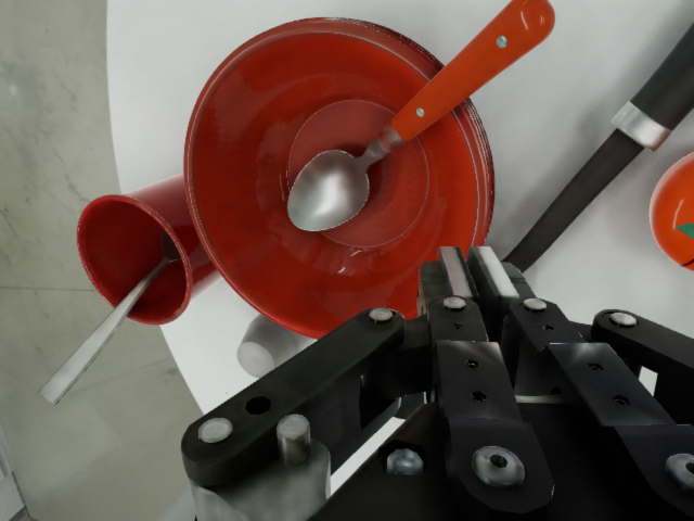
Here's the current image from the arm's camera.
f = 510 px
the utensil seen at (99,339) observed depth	0.323 metres
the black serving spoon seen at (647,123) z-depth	0.224 metres
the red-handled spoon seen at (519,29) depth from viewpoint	0.165 metres
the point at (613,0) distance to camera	0.237 metres
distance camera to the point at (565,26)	0.248 metres
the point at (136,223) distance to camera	0.364 metres
